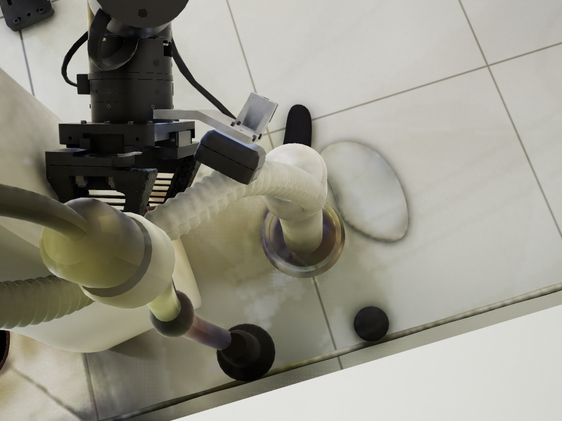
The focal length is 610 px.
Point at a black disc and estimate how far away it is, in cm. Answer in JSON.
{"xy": [372, 318], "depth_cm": 71.1}
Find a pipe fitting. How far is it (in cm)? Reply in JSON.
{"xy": [112, 240], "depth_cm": 28.4}
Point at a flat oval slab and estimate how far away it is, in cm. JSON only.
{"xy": [365, 204], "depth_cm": 76.1}
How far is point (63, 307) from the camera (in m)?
0.37
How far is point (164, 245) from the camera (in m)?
0.34
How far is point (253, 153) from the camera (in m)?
0.40
